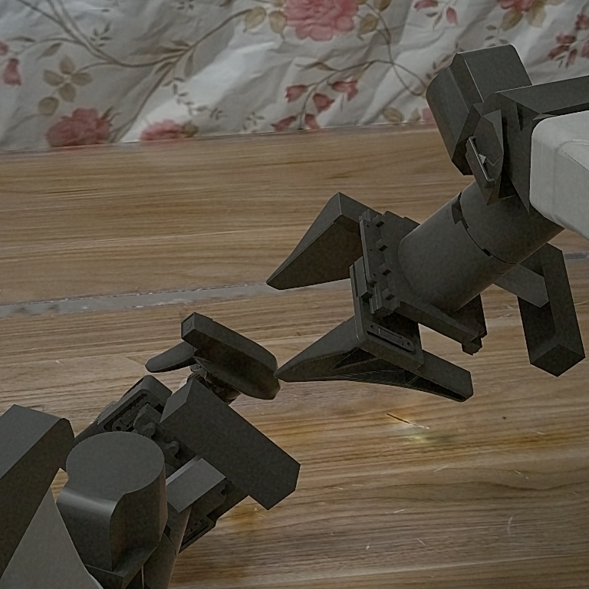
the surface at (436, 20) → the black sprayer near (215, 363) length: 0.7 m
viewer distance to the black sprayer near (215, 363): 1.1 m
the surface at (436, 20) camera distance: 1.7 m
camera depth of the surface at (32, 249): 1.6 m
